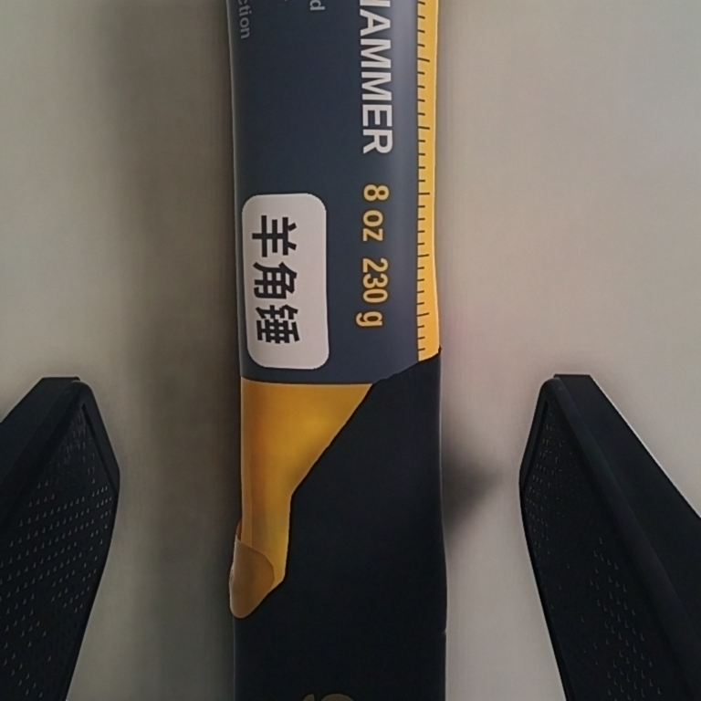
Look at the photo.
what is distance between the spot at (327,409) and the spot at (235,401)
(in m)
The distance is about 0.027 meters.

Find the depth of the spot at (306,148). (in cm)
I'd say 8.0 centimeters.

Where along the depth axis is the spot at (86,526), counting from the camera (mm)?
The depth is 91 millimeters.

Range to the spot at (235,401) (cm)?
The depth is 10.9 centimeters.

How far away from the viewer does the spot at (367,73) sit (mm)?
It's 78 millimeters away.

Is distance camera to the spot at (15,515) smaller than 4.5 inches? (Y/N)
Y

